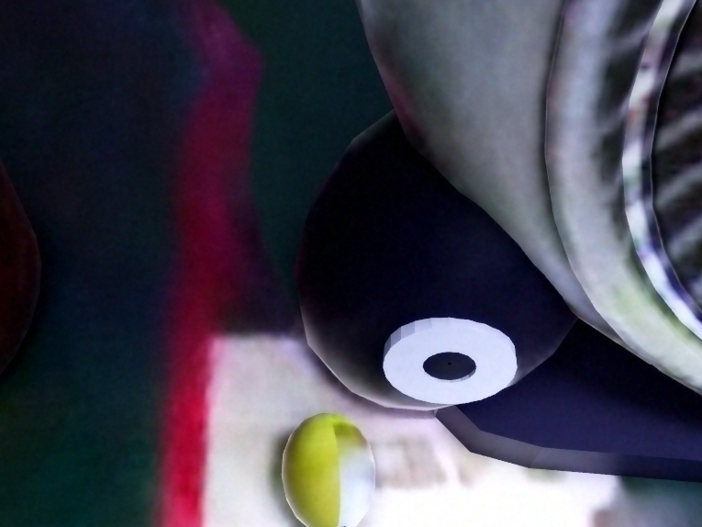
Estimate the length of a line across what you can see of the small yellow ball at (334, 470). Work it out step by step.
True span ~ 1.9 cm
Endpoints: (281, 470), (375, 470)
Apparent span = 375 - 281 = 94 px
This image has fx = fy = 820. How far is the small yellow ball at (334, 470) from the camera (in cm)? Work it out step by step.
Depth = focal length * true span / apparent span = 820 * 1.9 / 94 = 16.6 cm
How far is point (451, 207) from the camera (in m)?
0.140
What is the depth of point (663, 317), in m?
0.136
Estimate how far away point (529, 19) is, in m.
0.106
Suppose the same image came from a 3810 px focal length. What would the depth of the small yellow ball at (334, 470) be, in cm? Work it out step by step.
Depth = focal length * true span / apparent span = 3810 * 1.9 / 94 = 77.0 cm
